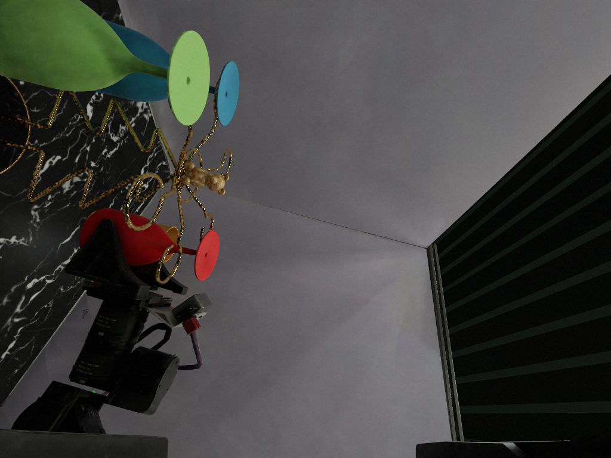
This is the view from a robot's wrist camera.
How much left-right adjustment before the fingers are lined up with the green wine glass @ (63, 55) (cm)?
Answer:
left 18.6 cm
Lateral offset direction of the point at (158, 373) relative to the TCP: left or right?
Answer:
left
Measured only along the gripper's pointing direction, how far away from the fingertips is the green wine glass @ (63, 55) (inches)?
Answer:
about 5.0 in
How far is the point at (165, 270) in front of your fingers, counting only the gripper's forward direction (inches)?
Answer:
about 13.7 in
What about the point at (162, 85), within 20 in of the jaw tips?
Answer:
yep
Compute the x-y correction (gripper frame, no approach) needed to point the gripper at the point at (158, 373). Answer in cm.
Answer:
left 18.4 cm, down 12.8 cm
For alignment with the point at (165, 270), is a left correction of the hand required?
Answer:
yep
